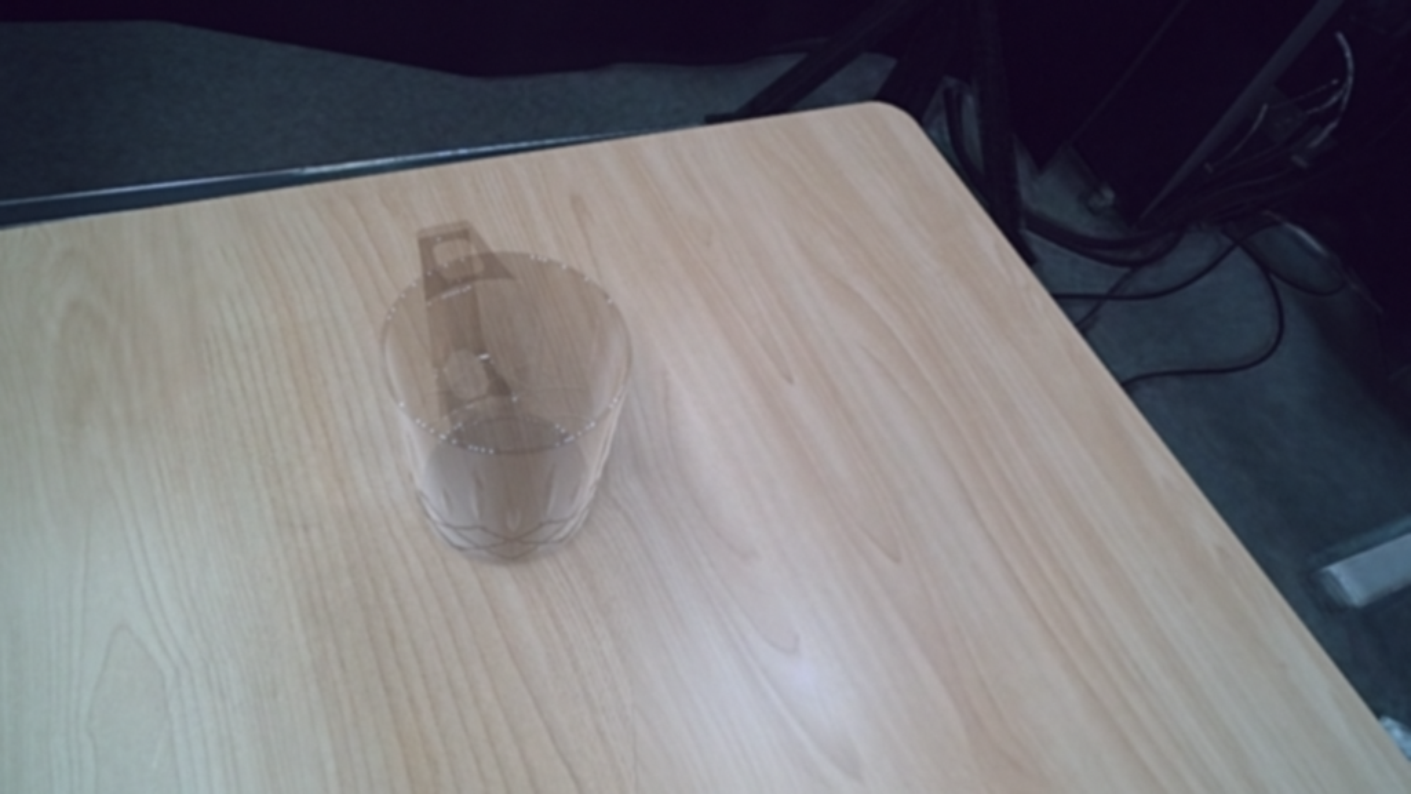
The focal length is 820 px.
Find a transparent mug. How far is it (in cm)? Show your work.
Position in the image: (536, 389)
Opposite edges: (443, 544), (539, 256)
Span in pixels = √((539 - 443)² + (544 - 256)²) = 304 px
Actual span ≈ 11.4 cm
Depth = focal length · actual span / span in pixels = 820 · 11.4 / 304 = 30.8 cm
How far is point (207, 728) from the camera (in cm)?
27.2
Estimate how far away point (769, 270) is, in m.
0.433
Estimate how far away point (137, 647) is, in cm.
28.0
